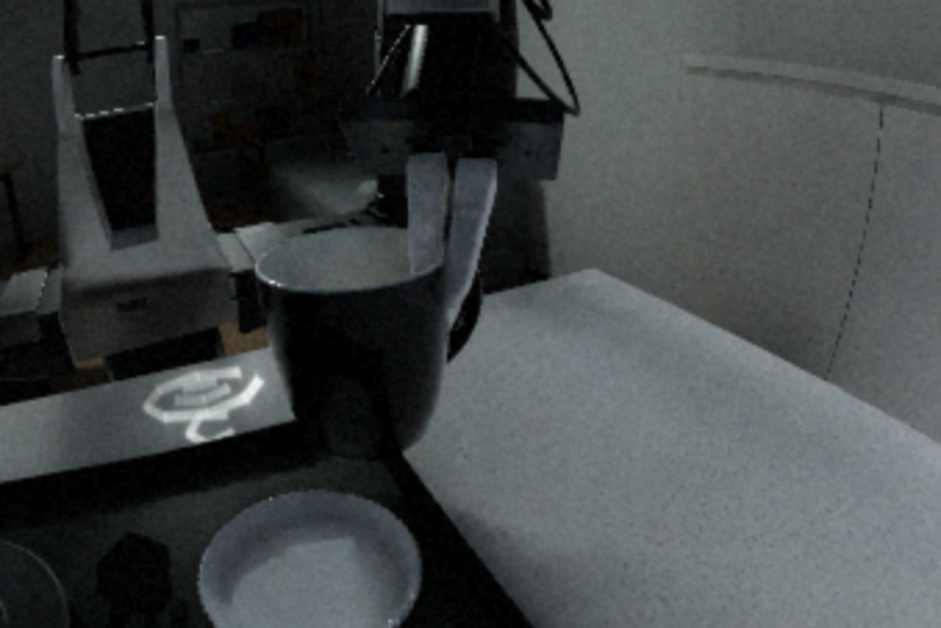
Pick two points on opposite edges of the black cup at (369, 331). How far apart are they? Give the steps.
True size ≈ 12.2 cm
Edge pixels: (369, 227), (369, 460)
Size in the image = 460 − 227 = 233 px
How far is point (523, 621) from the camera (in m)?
0.187
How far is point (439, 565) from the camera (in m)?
0.234
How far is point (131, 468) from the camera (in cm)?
28.0
